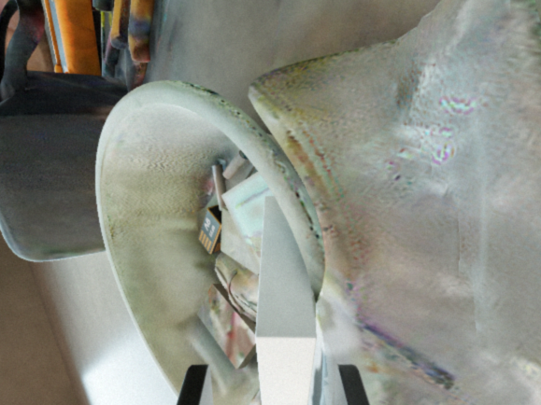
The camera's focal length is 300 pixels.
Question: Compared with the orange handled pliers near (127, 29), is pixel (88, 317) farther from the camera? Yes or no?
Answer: Yes.

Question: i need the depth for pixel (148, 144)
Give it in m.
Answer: 0.246 m.

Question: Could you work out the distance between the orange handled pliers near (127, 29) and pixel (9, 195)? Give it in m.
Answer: 0.228 m.

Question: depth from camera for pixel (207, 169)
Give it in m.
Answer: 0.296 m.

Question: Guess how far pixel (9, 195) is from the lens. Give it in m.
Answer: 0.333 m.

